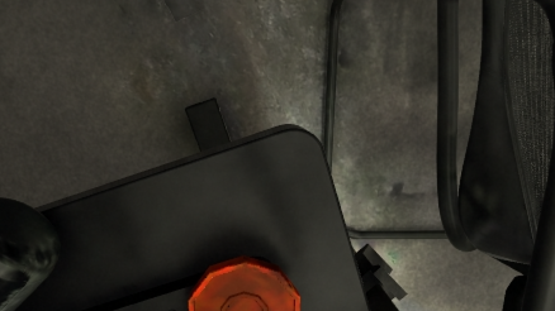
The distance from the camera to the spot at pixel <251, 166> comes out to 22 centimeters.
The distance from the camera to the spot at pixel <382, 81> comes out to 97 centimeters.
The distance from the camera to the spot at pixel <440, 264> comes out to 109 centimeters.
